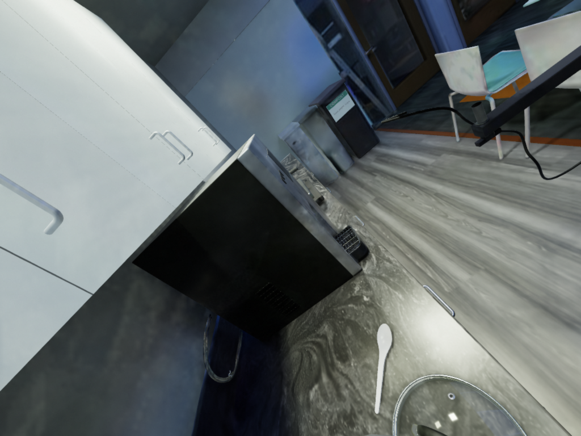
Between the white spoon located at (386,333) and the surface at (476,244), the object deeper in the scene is the surface at (476,244).
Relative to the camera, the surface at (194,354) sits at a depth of 25 inches.
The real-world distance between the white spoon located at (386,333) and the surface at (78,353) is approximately 25 inches.
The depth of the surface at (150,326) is 23 inches.
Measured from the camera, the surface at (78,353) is 17 inches away.
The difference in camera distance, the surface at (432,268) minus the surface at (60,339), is 37 inches.
